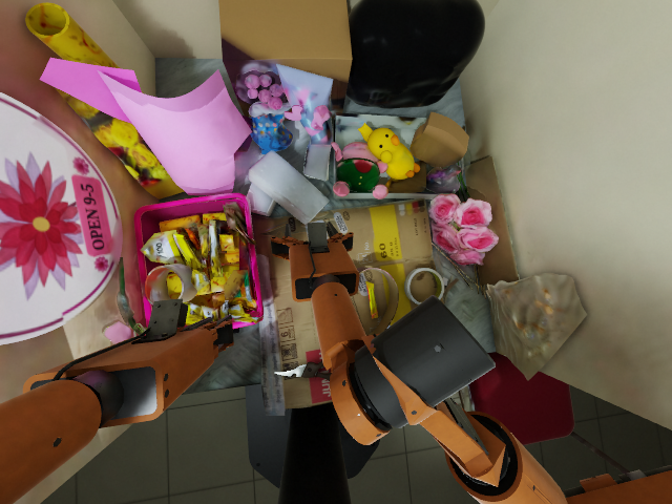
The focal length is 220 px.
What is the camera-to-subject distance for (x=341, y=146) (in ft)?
1.95

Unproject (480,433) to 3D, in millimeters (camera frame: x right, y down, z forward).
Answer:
(114, 142, 177)

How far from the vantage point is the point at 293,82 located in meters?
0.42

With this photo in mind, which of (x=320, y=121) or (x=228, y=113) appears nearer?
(x=228, y=113)

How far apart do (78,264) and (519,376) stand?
1.27m

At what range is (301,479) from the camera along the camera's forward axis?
0.46 metres

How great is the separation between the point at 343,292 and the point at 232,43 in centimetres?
50.2

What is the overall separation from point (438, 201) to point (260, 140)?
0.45m

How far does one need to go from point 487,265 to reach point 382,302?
29.1 cm

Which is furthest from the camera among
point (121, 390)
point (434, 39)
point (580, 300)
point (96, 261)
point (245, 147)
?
point (245, 147)

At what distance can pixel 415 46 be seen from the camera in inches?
17.56

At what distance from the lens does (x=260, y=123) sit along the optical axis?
0.48 meters

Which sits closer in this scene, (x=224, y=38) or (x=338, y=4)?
(x=224, y=38)

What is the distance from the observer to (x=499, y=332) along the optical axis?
1.915 feet

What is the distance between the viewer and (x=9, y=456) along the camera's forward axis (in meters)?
0.09

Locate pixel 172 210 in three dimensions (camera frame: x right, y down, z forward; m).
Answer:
(-0.352, -0.090, 0.485)

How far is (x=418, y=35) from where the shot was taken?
17.01 inches
